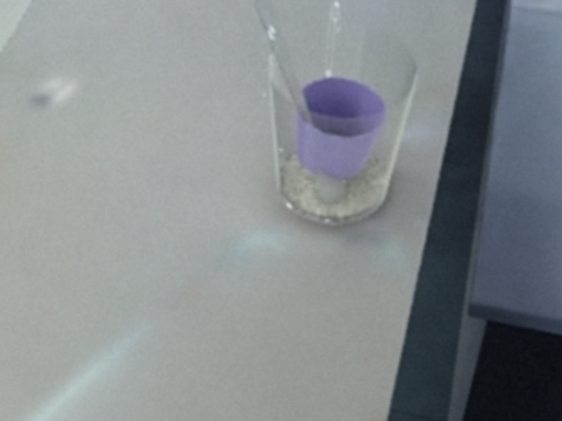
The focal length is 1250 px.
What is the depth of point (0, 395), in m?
0.845
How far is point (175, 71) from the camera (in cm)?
106.8
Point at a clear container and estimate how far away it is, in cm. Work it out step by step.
Location: (326, 173)
Edge pixels: (333, 1), (359, 219)
Apparent span = sqrt((359 - 333)^2 + (219 - 1)^2) = 220 px
Actual span: about 16.3 cm
Depth = focal length * actual span / apparent span = 1250 * 16.3 / 220 = 92.6 cm
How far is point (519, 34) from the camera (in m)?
1.504
